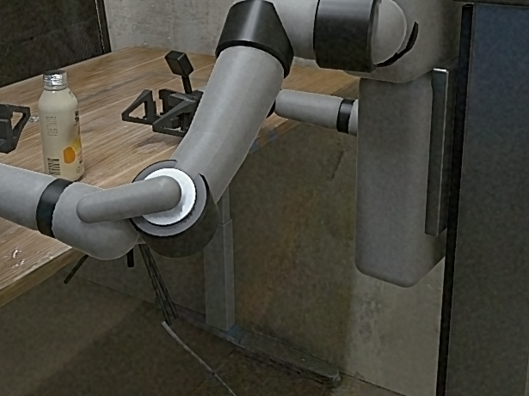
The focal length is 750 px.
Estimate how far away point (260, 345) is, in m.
2.17
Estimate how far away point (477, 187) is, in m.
0.90
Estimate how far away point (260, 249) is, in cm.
214.2
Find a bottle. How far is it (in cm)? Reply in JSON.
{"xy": [64, 126], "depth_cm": 121.2}
